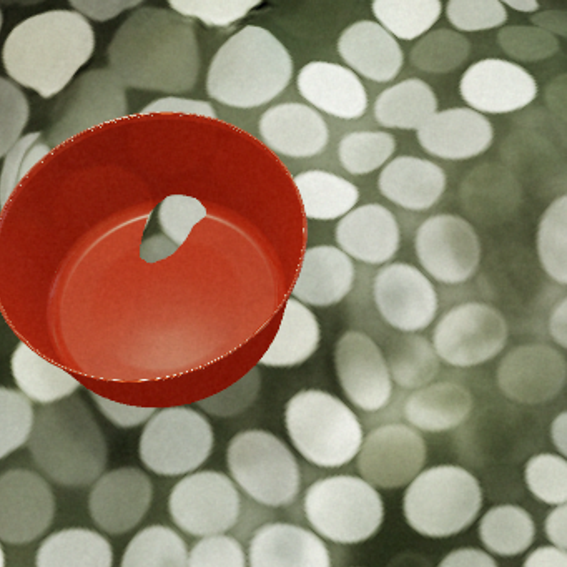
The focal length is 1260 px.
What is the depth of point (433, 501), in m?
0.47
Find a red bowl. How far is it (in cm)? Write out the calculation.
Position in the image: (82, 260)
Opposite edges: (69, 375), (235, 126)
Size in pixels = sqrt((235 - 69)**2 + (375 - 126)**2) = 299 px
Actual size ~ 11.6 cm
Distance from the camera = focal length * actual size / size in pixels = 1260 * 11.6 / 299 = 48.9 cm
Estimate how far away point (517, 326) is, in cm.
49.4
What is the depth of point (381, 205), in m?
0.51
